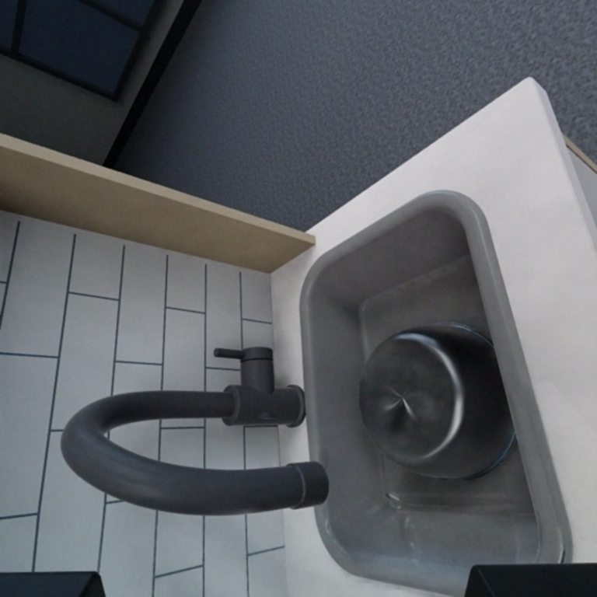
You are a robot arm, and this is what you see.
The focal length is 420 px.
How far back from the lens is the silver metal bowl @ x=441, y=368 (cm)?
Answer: 27.9 centimeters.
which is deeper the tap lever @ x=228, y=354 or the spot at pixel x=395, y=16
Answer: The spot at pixel x=395, y=16.
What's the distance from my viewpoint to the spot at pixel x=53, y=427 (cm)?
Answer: 28.1 centimeters.
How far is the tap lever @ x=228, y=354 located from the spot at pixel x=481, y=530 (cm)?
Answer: 21.7 centimeters.
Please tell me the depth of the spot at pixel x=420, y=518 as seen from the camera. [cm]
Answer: 31.4 centimeters.
